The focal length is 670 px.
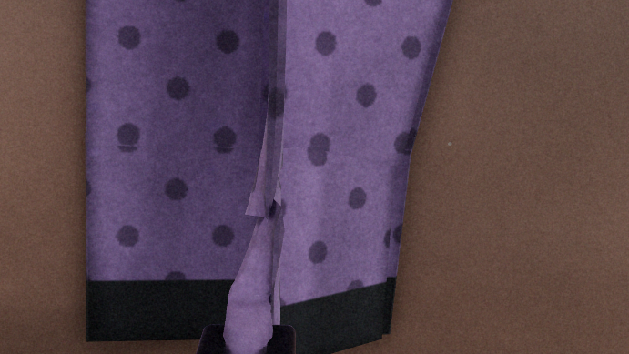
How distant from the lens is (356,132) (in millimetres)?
246

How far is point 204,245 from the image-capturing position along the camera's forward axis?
0.257m

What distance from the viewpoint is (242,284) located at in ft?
0.524

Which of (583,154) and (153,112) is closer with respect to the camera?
(153,112)

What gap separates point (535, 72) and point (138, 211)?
167mm

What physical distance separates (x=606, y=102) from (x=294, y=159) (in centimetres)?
13.8

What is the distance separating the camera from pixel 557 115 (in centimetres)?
27.9

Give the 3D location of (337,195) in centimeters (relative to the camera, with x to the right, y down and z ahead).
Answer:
(0.8, 0.7, 24.6)

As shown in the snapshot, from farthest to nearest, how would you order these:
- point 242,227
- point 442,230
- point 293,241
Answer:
1. point 442,230
2. point 242,227
3. point 293,241

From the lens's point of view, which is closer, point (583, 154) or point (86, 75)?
point (86, 75)

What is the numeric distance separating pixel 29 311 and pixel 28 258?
0.070 feet

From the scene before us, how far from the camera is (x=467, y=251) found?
28.1 centimetres

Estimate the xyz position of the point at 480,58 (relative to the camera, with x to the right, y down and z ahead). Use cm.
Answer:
(6.6, -4.7, 26.9)

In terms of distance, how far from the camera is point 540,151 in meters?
0.280

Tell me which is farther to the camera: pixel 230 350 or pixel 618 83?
pixel 618 83

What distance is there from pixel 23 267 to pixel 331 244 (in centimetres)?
11.9

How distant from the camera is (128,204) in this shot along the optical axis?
25.0 centimetres

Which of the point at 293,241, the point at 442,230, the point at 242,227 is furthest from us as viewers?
the point at 442,230

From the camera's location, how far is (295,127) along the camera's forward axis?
234mm

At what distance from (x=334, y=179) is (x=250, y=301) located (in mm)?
95

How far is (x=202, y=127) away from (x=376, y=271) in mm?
87

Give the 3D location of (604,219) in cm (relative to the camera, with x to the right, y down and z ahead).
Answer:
(12.2, 1.8, 29.0)

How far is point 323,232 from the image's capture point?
24.5cm
